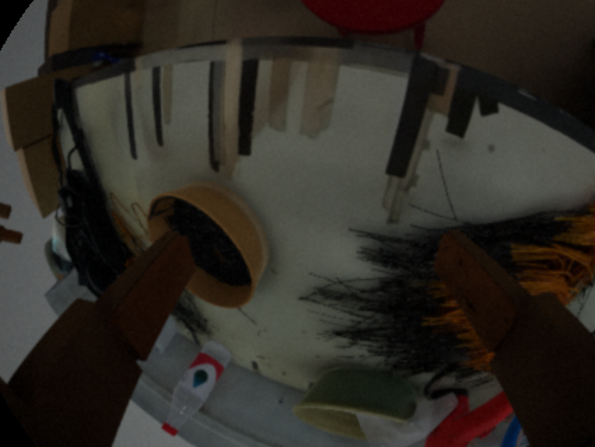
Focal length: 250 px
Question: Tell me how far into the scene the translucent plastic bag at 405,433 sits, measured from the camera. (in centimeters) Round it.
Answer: About 22 centimeters

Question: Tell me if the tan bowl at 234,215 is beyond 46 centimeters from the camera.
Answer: No

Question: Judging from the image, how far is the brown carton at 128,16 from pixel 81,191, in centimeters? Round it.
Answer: About 125 centimeters

